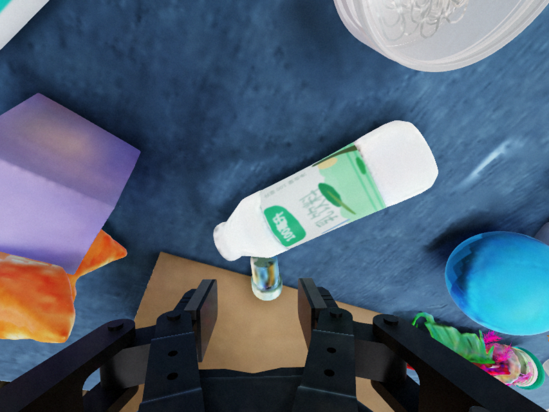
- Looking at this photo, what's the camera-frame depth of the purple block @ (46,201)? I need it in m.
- 0.107 m
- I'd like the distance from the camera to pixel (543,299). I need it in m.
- 0.154 m
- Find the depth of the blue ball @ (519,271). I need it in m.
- 0.159 m
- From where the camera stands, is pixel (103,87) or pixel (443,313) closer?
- pixel (103,87)
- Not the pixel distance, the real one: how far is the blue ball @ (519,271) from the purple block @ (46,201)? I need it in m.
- 0.233 m
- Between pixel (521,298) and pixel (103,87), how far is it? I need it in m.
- 0.241 m
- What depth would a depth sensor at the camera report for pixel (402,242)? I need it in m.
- 0.204 m
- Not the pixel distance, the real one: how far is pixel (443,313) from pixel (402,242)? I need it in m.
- 0.125 m
